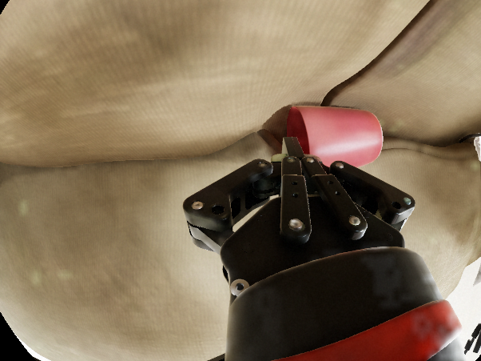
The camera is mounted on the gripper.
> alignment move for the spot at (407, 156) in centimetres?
16.0 cm right; 2.2 cm down
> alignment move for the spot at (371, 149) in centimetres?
8.7 cm right; 0.5 cm down
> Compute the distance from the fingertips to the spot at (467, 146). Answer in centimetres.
30.2 cm
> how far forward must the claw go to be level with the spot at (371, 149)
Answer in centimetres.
0.9 cm
